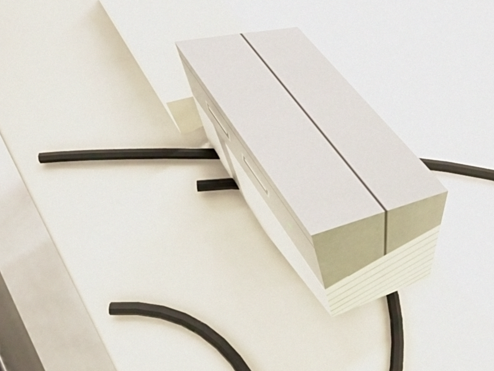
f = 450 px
measured distance the cables at (55,155) to the rectangular block at (383,207) (centimeters) ... 14
max dimension of the rectangular block at (383,207) (centimeters) ... 10
the rectangular block at (383,207) or the cables at (55,155) in front ... rectangular block
